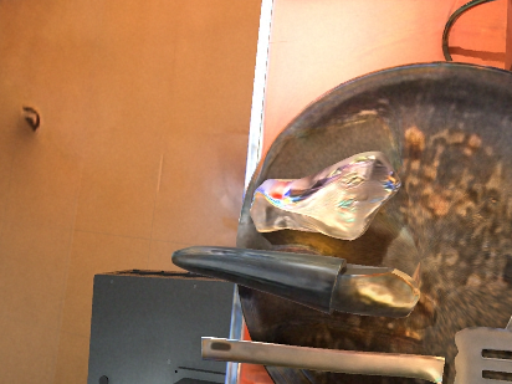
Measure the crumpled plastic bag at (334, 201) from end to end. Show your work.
Real size ≈ 14.1 cm
Opposite edges: (254, 225), (401, 183)
Size in the image = √((401 − 254)² + (225 − 183)²) = 153 px
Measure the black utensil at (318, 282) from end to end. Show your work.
Real size ≈ 22.3 cm
Opposite edges: (171, 254), (417, 302)
Size in the image = √((417 − 171)² + (302 − 254)²) = 251 px
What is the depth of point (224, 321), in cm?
86.2
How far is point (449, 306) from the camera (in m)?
0.344
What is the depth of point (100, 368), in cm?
96.0
